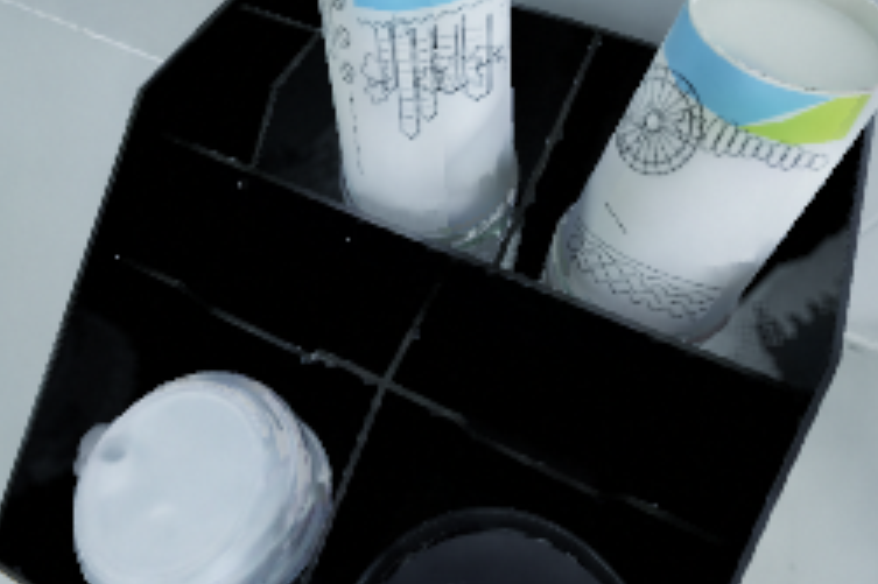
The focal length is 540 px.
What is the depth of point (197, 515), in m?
0.20
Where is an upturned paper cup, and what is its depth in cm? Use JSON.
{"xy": [421, 169], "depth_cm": 20.4}
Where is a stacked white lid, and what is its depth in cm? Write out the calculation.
Pixel: (155, 470)
Endpoints: (77, 494), (300, 494)
Apparent size = 300 − 77 = 223 px
Actual size ≈ 8.2 cm
Distance = focal length × actual size ÷ apparent size = 540 × 8.2 ÷ 223 = 19.9 cm
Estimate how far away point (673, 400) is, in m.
0.21
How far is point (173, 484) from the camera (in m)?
0.21
